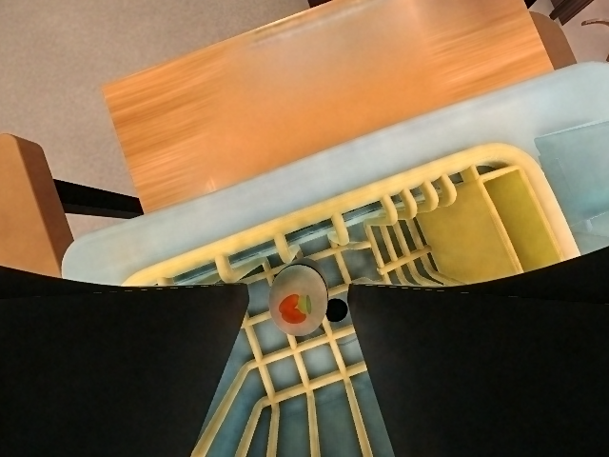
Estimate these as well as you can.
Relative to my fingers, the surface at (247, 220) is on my left.
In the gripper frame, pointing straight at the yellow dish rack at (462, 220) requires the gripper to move up.
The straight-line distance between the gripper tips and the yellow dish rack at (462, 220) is 85 mm.
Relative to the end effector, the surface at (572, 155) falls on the right.
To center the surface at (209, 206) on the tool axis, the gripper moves 40 mm left and 42 mm up.
